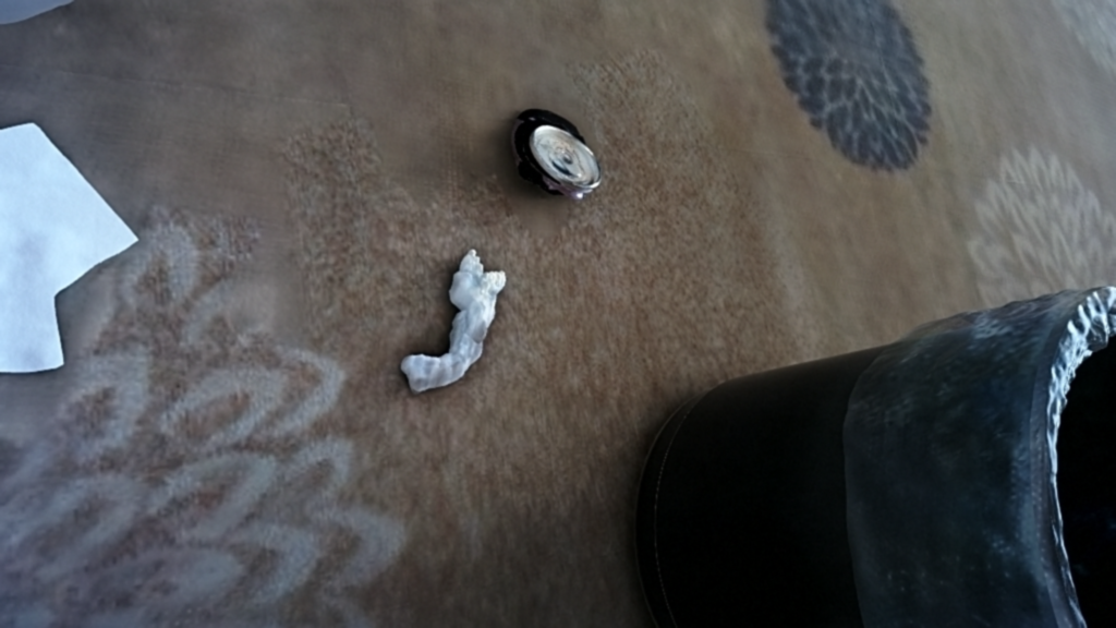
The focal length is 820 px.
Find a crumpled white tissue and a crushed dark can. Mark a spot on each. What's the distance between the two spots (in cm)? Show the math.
Crumpled white tissue: pixel (481, 304), depth: about 50.1 cm
Crushed dark can: pixel (560, 153), depth: about 54.2 cm
Offset across the image: about 11.3 cm
Depth offset = 54.2 - 50.1 = 4.1 cm
Total distance = sqrt(offset across the image^2 + depth offset^2) = sqrt(11.3^2 + 4.1^2) = 12.0 cm
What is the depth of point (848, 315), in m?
0.73
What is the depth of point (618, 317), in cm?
58.5
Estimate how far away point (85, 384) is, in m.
0.39
